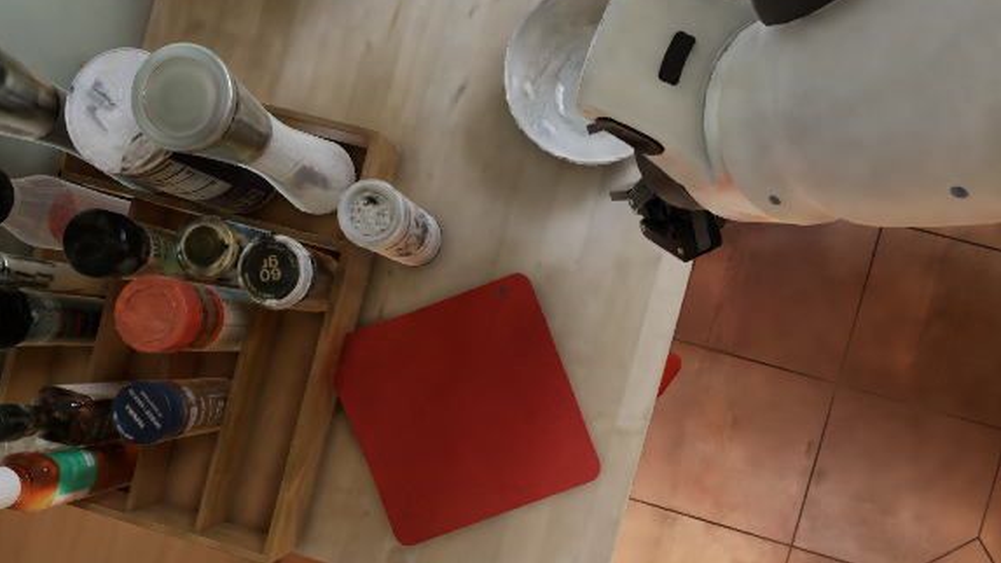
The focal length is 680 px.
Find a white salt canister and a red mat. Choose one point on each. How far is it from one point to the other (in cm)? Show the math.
White salt canister: pixel (367, 217), depth ≈ 48.4 cm
Red mat: pixel (460, 444), depth ≈ 58.1 cm
Gap across the image ≈ 18.5 cm
Depth gap = 58.1 - 48.4 = 9.7 cm
Distance = √(gap across the image² + depth gap²) = √(18.5² + 9.7²) = 20.9 cm
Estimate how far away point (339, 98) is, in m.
0.597
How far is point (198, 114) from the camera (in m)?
0.398
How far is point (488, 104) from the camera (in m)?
0.586
